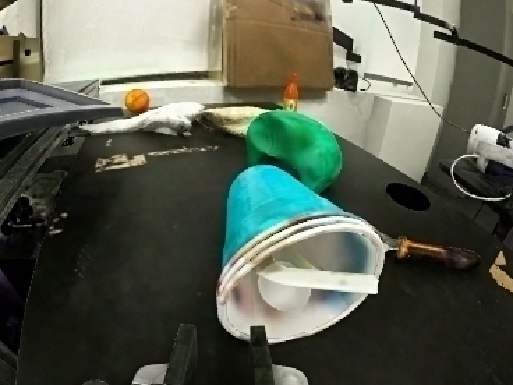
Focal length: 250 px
Q1. Give the lateral move that would center the gripper on the grey-blue bin lid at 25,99. Measure in inches. Number only. Positive means right.
A1. -12.3

Q2. how much further forward from the gripper tips to the blue cup at 266,236
Measure in inches. Number only.
A2. 0.5

Q3. Does the hand have to go higher or lower in its camera image to point at the blue cup at 266,236?
A3. up

Q4. what in-plane offset gets the end effector aligned with the white cloth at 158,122 in the wrist cam view
Measure in inches. Number only. Count right and down as positive.
A4. (-4.9, -5.3)

